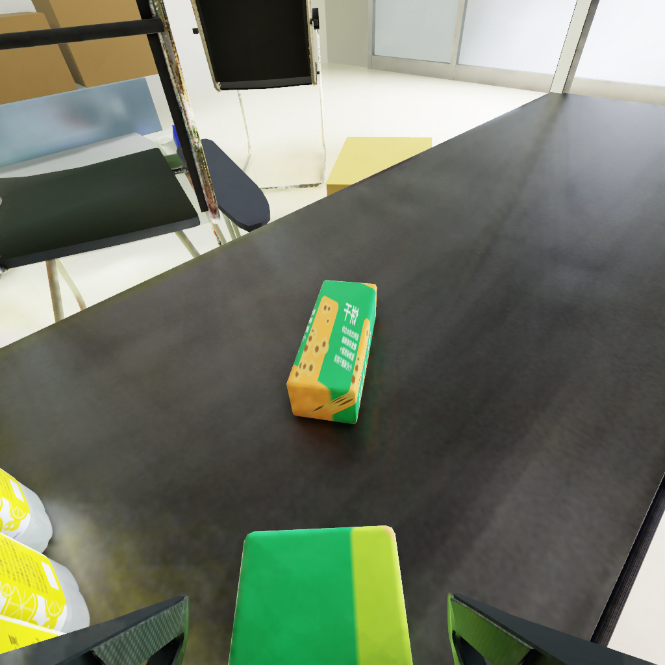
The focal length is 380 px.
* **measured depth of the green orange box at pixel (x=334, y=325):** 31.4 cm
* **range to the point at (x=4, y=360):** 36.4 cm
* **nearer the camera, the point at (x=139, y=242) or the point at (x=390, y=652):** The point at (x=390, y=652)
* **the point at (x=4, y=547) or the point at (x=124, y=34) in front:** The point at (x=4, y=547)
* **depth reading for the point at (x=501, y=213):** 51.9 cm
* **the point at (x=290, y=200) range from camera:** 183.1 cm
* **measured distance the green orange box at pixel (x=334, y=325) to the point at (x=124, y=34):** 54.0 cm
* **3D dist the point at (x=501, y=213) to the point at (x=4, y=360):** 60.3 cm
